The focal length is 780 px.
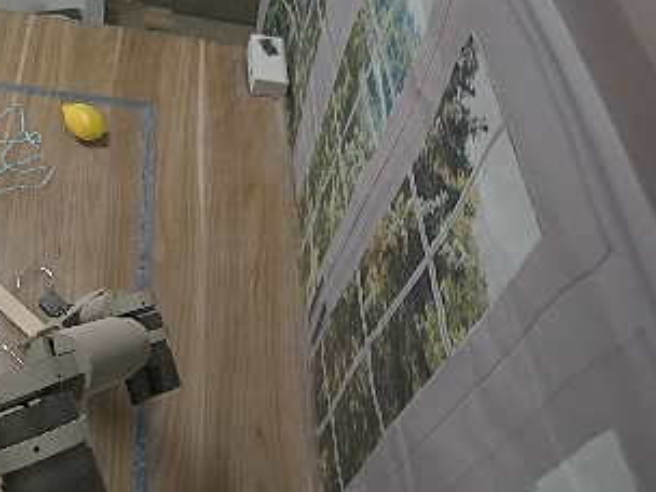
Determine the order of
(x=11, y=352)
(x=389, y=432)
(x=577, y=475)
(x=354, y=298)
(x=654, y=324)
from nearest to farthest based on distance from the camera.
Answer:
(x=654, y=324) → (x=577, y=475) → (x=389, y=432) → (x=354, y=298) → (x=11, y=352)

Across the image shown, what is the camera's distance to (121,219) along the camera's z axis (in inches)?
52.76

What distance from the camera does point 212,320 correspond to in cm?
127.1

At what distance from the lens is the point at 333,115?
4.037ft

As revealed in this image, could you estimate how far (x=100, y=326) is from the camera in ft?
2.57

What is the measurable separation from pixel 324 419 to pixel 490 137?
0.62 m

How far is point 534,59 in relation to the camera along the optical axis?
2.109 ft

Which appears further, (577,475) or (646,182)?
(577,475)

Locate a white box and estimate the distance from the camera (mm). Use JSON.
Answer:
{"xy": [272, 85], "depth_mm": 1585}

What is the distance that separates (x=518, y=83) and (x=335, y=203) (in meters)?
0.54

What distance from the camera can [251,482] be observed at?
1133 millimetres

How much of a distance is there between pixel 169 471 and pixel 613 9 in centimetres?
85.5

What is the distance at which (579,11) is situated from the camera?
1.940 ft

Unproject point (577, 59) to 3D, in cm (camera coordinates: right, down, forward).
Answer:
(18.8, -14.1, 59.2)

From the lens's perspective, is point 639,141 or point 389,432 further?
point 389,432

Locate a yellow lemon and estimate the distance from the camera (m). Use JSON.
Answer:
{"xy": [93, 128], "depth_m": 1.385}

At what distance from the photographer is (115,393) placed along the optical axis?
115.5cm

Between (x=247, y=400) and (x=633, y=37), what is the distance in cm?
84.5

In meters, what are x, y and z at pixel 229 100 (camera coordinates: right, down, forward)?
(-0.199, -0.295, 1.579)
